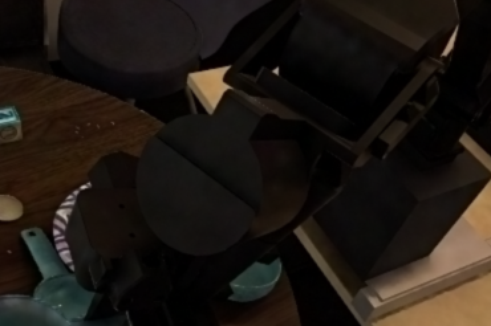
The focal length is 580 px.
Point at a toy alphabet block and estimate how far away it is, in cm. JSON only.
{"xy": [3, 117], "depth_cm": 68.2}
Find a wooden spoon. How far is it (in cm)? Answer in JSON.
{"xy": [3, 210], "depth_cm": 63.4}
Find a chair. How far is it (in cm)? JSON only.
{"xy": [113, 56], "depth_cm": 185.3}
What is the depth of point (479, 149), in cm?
120.5
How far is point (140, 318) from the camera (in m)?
0.343
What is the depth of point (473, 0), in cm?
32.4
